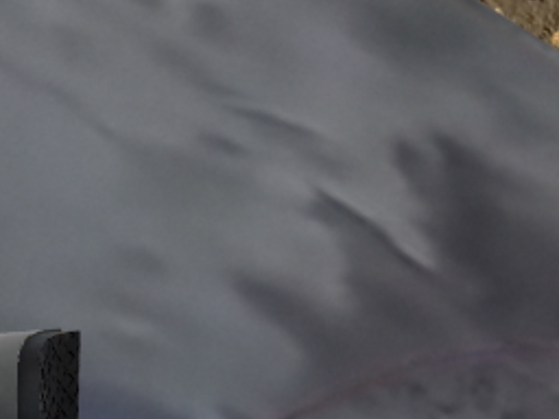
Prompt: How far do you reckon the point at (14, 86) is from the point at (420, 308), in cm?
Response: 13 centimeters

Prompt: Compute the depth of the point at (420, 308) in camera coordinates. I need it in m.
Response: Roughly 0.20 meters from the viewpoint.

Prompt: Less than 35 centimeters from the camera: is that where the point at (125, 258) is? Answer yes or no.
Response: yes

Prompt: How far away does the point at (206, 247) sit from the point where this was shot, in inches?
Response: Looks like 8 inches.

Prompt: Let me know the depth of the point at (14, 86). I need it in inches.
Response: About 8 inches from the camera.

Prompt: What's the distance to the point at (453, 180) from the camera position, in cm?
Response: About 21 centimeters from the camera.

